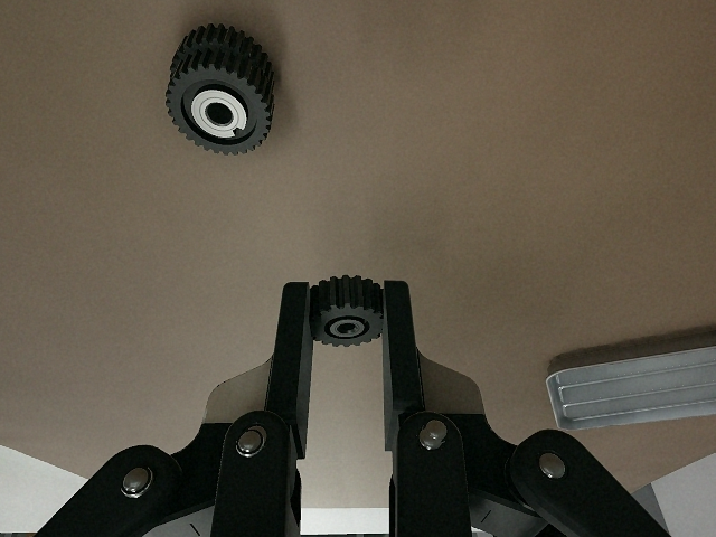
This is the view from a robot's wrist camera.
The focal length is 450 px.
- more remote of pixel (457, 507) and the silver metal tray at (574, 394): the silver metal tray at (574, 394)
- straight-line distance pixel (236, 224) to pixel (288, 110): 0.068 meters
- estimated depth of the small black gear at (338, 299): 0.112 meters
